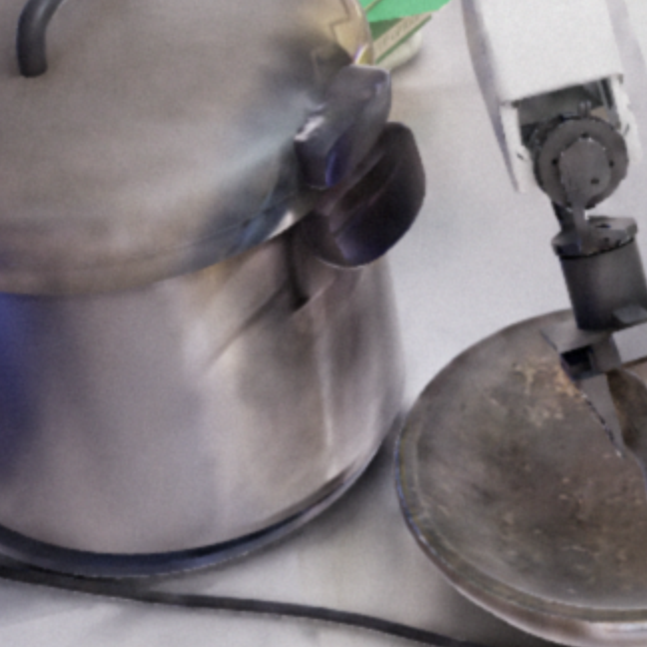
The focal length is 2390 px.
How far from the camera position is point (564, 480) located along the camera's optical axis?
1.845 metres

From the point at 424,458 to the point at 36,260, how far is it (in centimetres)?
35.6

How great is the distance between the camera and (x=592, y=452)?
1.865 m

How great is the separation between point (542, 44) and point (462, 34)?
2.391 ft

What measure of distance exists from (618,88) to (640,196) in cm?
49.2

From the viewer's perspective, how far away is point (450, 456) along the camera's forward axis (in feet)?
6.008

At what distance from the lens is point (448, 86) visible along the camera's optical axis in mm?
2327

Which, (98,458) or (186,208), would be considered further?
(98,458)

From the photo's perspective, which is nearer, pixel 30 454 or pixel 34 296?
pixel 34 296

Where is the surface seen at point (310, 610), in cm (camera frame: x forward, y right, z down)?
(180.8, -1.0, 21.8)

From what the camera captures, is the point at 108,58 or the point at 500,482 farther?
the point at 500,482

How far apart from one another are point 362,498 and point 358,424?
2.93 inches

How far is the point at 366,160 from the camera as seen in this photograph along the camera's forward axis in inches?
67.65

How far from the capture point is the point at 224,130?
1.654 metres

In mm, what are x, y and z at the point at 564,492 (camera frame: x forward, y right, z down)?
(1836, 185, 130)

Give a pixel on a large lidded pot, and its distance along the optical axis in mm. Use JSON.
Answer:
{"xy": [72, 322], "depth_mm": 1689}

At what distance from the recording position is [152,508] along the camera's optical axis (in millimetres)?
1810

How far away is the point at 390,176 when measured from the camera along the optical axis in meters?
1.731
